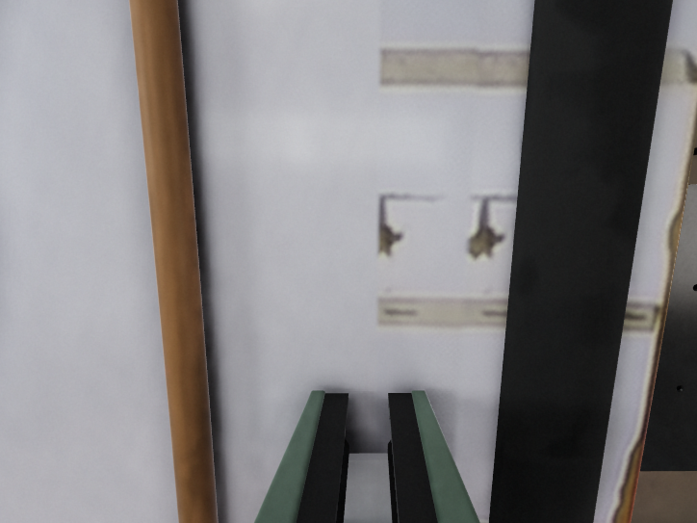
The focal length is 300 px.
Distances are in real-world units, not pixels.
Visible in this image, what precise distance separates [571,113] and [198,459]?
15.1cm

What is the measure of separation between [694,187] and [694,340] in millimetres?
266

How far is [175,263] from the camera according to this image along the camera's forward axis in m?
0.09

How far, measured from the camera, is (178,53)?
0.08m

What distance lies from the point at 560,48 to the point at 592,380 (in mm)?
100

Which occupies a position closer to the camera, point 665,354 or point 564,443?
point 564,443

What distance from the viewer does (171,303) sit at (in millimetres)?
91

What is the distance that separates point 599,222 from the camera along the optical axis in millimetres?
82

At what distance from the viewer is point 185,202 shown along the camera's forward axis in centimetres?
8.6

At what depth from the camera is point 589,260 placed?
85 mm

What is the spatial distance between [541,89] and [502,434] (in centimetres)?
10.8

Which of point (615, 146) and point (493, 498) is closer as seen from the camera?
point (615, 146)

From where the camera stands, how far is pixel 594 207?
0.266 feet

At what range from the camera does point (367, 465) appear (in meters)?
0.11

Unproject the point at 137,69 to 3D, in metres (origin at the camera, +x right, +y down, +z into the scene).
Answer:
(-0.053, -0.050, 0.075)

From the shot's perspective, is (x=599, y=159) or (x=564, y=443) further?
(x=564, y=443)

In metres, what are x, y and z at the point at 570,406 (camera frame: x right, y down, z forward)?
(0.073, 0.045, 0.099)
